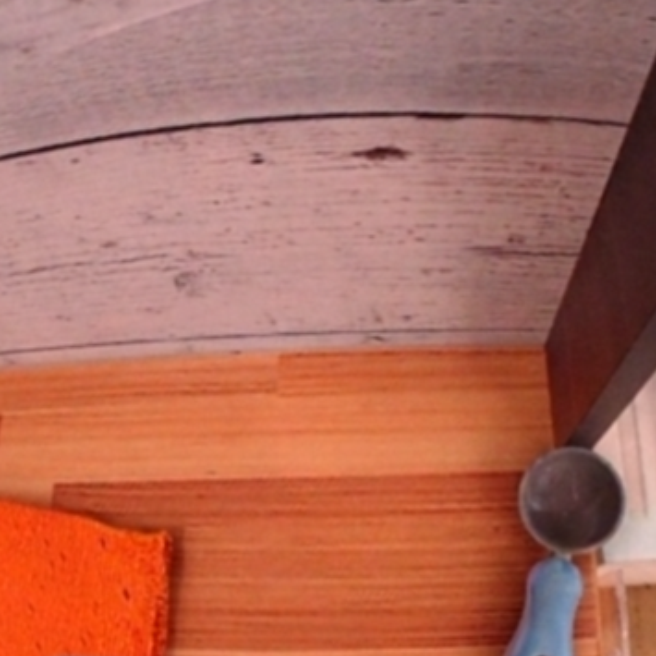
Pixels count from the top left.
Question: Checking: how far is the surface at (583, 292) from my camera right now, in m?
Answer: 0.186 m from the camera.

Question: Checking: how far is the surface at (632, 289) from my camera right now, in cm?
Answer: The depth is 14.1 cm.

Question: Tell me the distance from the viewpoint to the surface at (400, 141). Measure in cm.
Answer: About 15.3 cm.

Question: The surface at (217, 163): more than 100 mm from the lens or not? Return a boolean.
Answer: true

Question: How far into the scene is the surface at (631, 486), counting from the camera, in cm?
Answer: Looks like 21.4 cm.

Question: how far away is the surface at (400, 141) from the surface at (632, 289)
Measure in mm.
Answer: Somewhere around 63 mm.

